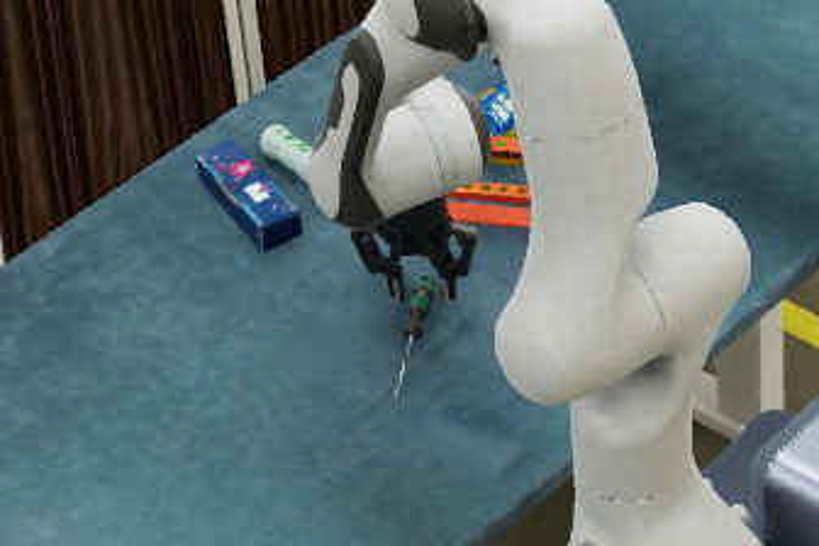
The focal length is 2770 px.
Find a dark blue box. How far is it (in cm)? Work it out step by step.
Pixel: (218, 166)
Opposite edges: (229, 213), (270, 178)
Size in pixels = sqrt((270 - 229)^2 + (213 - 178)^2) = 54 px
Actual size: about 6.0 cm
Distance = focal length * actual size / size in pixels = 2770 * 6.0 / 54 = 307.8 cm
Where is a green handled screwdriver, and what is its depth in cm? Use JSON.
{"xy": [422, 286], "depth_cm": 295.9}
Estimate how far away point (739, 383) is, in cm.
374.1
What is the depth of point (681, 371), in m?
2.458
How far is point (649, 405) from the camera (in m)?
2.473
